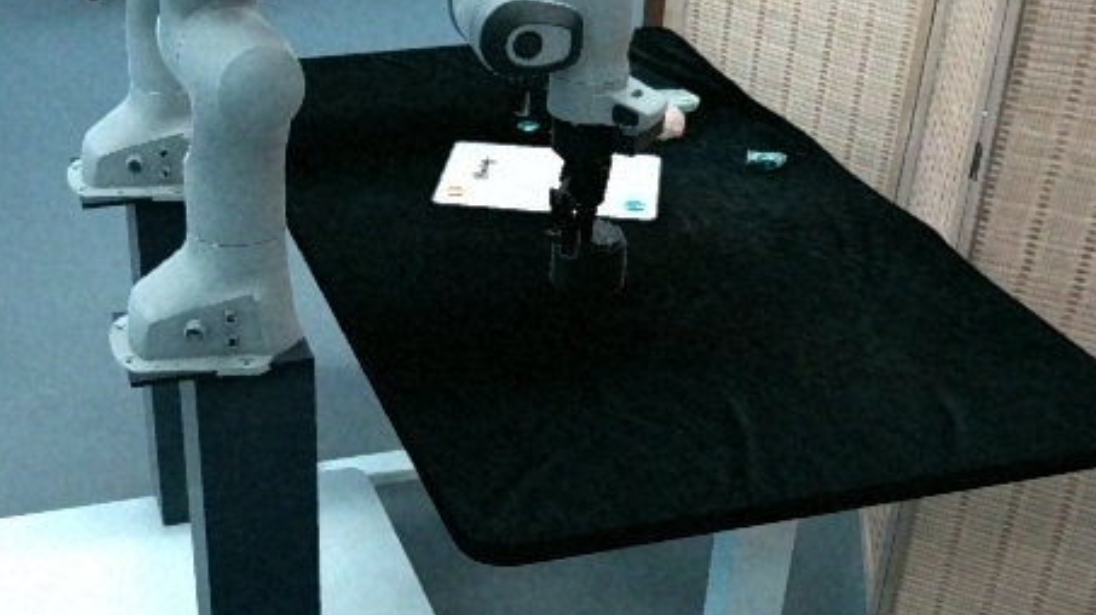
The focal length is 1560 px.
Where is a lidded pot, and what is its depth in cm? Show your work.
Pixel: (598, 279)
Edges: (551, 263), (623, 263)
Span in pixels = 623 - 551 = 72 px
Actual span ≈ 8.7 cm
Depth = focal length × actual span / span in pixels = 1560 × 8.7 / 72 = 188.5 cm
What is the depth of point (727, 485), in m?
1.567
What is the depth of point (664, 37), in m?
2.776
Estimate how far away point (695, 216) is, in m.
2.121
